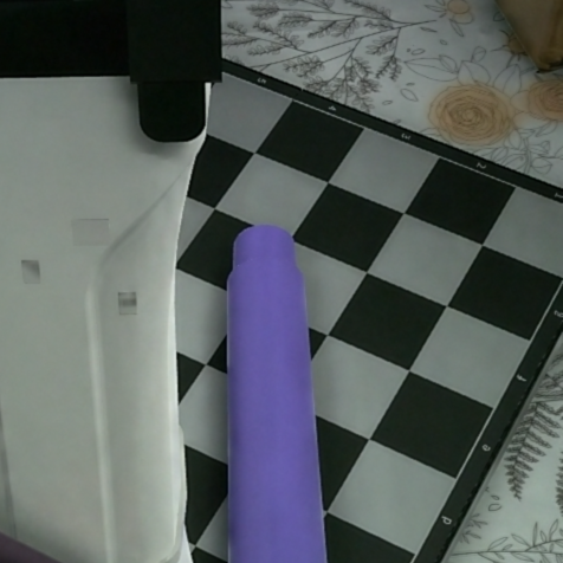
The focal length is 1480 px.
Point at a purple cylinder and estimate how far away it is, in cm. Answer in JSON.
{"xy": [266, 424], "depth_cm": 53.0}
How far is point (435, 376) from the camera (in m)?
0.58
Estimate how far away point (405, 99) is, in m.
0.69
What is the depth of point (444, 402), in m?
0.57
